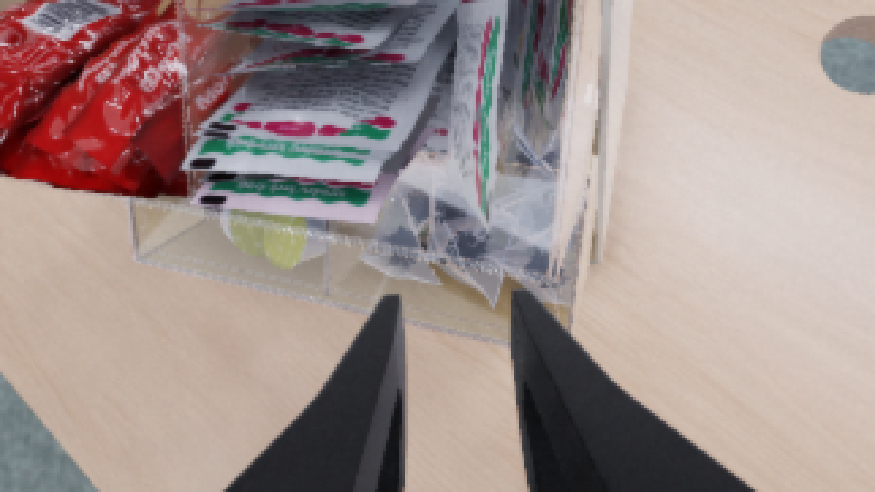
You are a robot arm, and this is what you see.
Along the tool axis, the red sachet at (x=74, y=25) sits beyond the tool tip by 15 centimetres.
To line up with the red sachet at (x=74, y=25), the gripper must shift left.
